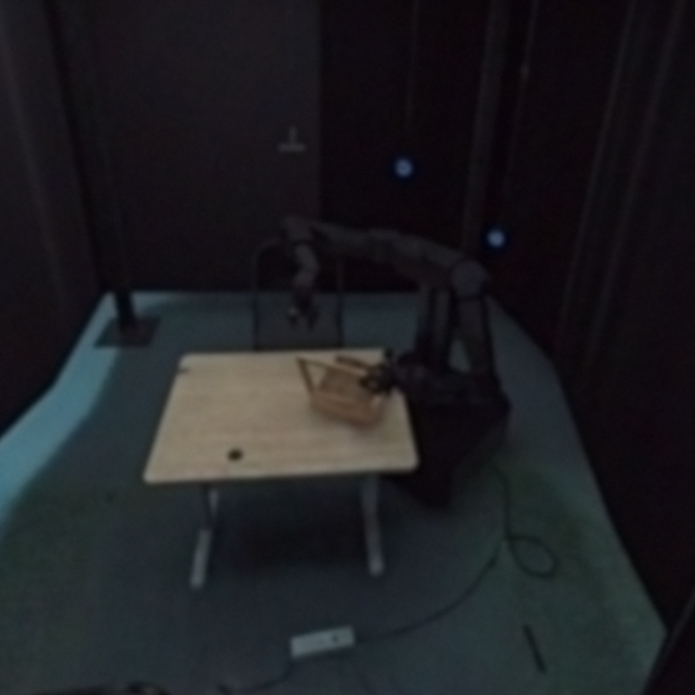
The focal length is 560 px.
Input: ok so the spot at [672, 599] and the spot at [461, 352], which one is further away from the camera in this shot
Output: Looks like the spot at [461, 352].
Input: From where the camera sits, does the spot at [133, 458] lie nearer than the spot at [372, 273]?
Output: yes
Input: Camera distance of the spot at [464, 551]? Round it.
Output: Approximately 7 ft.
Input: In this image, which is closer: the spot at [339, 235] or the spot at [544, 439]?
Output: Should be the spot at [339, 235].
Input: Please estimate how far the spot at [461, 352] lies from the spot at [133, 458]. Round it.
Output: They're about 6 ft apart.
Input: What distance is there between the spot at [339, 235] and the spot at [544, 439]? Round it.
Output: 5 ft
